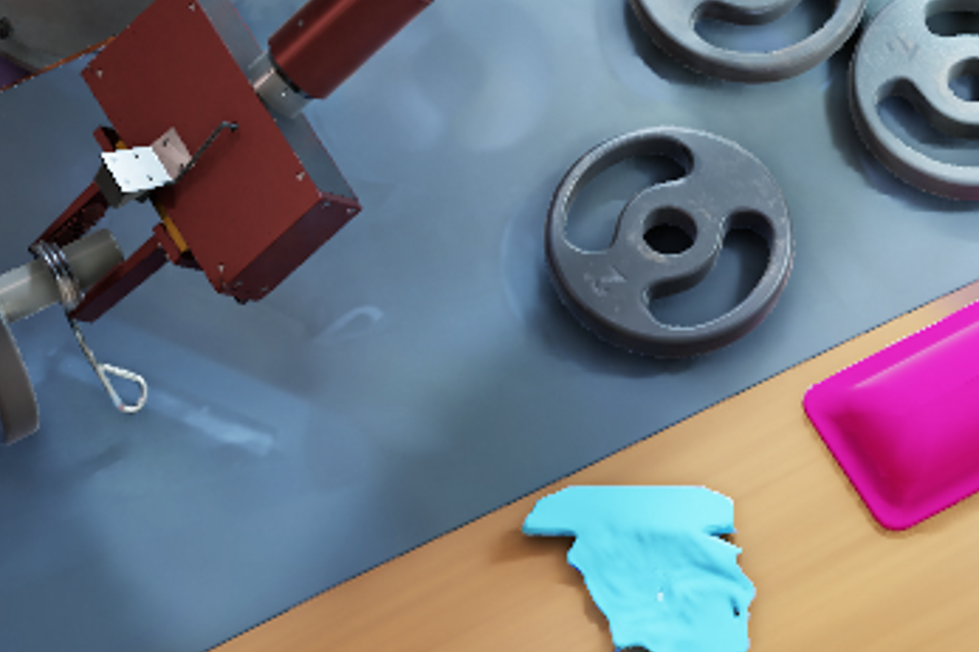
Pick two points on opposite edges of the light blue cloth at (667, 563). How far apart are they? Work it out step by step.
Physical span ≈ 9.4 cm
Edge pixels: (601, 611), (733, 516)
Span in the image = √((733 - 601)² + (611 - 516)²) = 163 px
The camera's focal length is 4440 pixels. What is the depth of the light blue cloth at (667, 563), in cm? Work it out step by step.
Distance from the camera = focal length · physical span / span in the image = 4440 · 9.4 / 163 = 256.0 cm
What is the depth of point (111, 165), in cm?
242.6
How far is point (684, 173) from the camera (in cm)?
262.0
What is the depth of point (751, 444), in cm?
254.0
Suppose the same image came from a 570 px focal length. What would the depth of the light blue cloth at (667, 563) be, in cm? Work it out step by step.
Distance from the camera = focal length · physical span / span in the image = 570 · 9.4 / 163 = 32.9 cm
